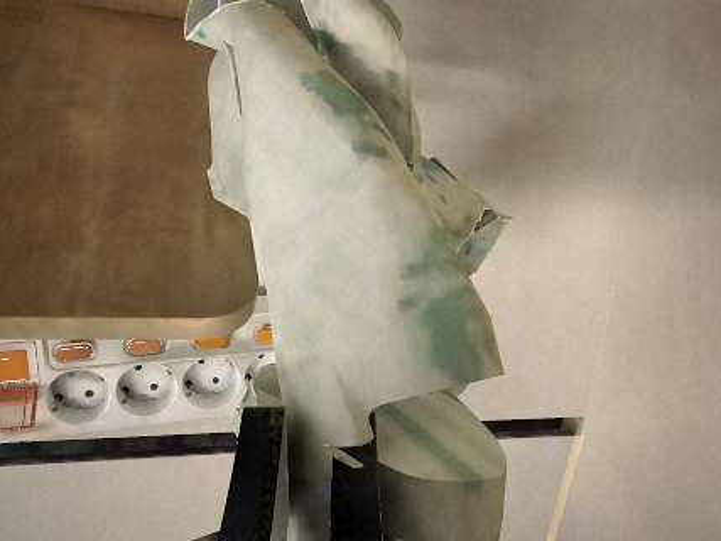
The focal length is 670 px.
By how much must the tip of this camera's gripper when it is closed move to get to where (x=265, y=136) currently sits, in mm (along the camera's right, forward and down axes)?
(-9, 3, -58)

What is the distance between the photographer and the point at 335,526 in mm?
94

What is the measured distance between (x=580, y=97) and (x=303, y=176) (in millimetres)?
431

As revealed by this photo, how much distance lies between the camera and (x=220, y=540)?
0.300 feet

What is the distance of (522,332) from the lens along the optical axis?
562 millimetres

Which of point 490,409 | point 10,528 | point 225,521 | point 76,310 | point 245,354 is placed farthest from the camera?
point 490,409

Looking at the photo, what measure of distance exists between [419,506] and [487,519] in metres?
0.013

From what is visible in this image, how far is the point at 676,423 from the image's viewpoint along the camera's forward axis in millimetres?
652

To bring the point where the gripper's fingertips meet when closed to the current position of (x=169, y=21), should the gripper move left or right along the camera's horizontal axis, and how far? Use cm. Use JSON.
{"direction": "left", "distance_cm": 10.0}

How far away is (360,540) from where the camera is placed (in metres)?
0.093

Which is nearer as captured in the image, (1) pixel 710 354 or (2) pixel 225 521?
(2) pixel 225 521

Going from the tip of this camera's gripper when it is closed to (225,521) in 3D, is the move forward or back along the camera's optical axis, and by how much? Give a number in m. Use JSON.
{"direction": "back", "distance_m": 0.027}

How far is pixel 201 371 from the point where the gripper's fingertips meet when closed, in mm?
361

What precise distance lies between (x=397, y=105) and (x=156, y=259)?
0.116 m

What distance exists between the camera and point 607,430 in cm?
63.0

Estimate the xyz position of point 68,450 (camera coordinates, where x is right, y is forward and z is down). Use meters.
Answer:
(-0.268, 0.607, 0.165)

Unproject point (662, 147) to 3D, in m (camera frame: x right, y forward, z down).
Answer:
(0.240, 0.534, -0.097)

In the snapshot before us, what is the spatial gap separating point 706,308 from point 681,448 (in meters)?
0.154

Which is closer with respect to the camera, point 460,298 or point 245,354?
point 460,298

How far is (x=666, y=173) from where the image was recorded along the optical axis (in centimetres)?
54.4

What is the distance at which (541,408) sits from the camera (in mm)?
598

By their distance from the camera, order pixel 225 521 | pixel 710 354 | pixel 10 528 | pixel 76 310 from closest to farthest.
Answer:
pixel 225 521, pixel 76 310, pixel 10 528, pixel 710 354

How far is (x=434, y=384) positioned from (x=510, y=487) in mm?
563

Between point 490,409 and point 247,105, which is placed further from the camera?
point 490,409

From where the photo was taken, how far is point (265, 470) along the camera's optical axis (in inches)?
4.02

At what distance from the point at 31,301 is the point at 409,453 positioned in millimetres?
138

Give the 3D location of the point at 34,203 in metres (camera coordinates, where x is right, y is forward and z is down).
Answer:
(-0.114, 0.231, -0.023)
